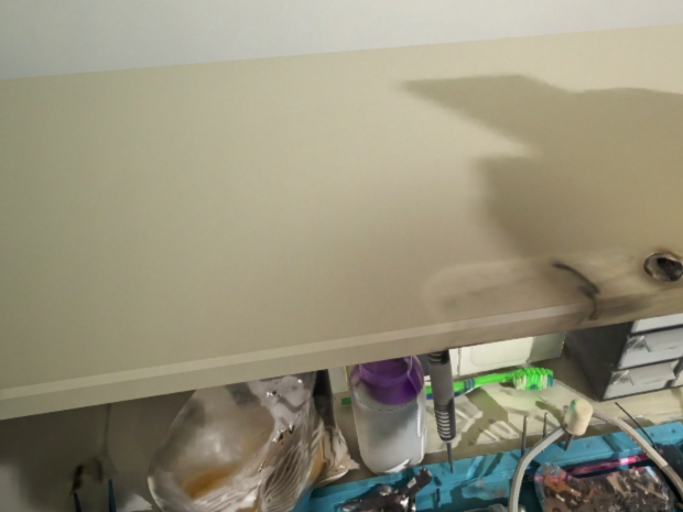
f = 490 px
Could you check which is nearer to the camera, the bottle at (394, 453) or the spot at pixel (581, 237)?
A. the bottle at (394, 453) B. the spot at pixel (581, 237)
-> B
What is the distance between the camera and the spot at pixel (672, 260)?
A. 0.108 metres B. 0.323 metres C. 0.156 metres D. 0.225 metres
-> C
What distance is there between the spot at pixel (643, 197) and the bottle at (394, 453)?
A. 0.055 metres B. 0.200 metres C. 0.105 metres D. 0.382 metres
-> B
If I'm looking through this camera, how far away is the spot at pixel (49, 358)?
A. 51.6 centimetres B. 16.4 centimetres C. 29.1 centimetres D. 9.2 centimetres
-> B
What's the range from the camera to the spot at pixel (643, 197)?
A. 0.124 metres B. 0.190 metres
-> B
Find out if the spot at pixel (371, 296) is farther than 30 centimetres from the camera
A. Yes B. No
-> B
